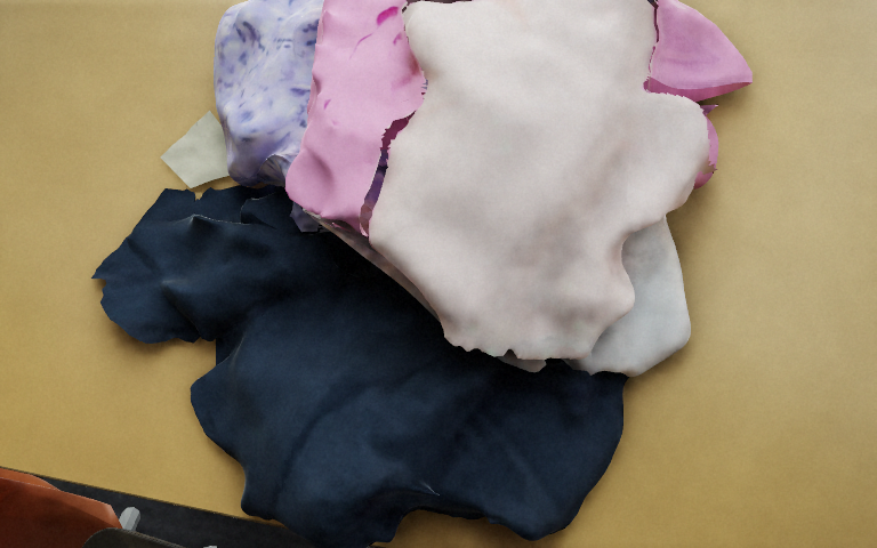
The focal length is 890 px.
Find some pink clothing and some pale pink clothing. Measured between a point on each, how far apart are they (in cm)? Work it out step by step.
Pink clothing: at (357, 67), depth ≈ 53.4 cm
Pale pink clothing: at (564, 172), depth ≈ 48.7 cm
Offset in the image plane ≈ 13.5 cm
Depth offset = 53.4 - 48.7 = 4.7 cm
Total distance = √(offset in the image plane² + depth offset²) = √(13.5² + 4.7²) = 14.3 cm
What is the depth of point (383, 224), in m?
0.485
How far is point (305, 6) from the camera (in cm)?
62.8
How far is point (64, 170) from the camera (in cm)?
69.2
